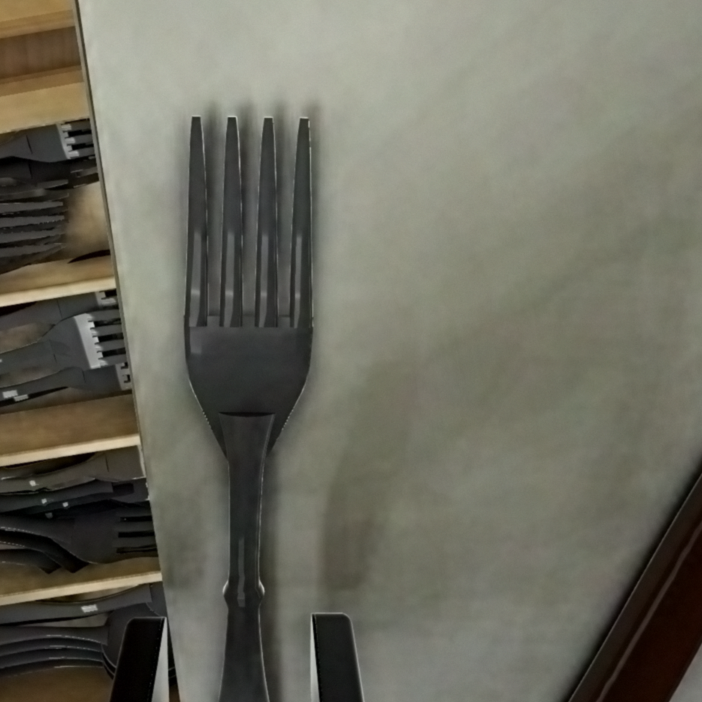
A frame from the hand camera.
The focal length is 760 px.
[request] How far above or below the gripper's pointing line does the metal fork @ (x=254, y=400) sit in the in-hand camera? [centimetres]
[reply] up 4.6cm
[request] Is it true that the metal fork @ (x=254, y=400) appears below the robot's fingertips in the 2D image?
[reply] no
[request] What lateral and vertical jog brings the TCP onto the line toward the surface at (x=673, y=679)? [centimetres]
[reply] right 8.3cm and down 1.2cm
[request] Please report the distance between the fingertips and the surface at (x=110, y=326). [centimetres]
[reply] about 20.7cm
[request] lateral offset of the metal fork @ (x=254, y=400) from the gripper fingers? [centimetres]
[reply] right 0.2cm
